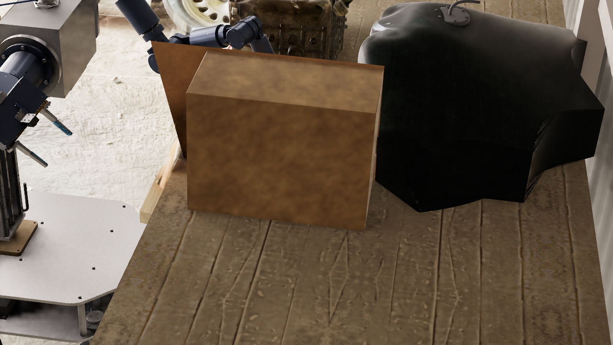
[INFO] the spot at (308, 188) depth from viewpoint: 9.3 ft
[INFO] distance camera to the brown box at (298, 148): 9.1 ft
[INFO] estimated depth of the brown board at (184, 69): 9.8 ft
[INFO] the spot at (411, 113) camera distance: 9.8 ft
[INFO] the black fuel tank at (505, 74) z-depth: 10.3 ft
[INFO] the spot at (435, 16) camera range: 10.8 ft
[INFO] the black fuel tank at (505, 74) to the brown box at (298, 148) dist: 2.5 ft
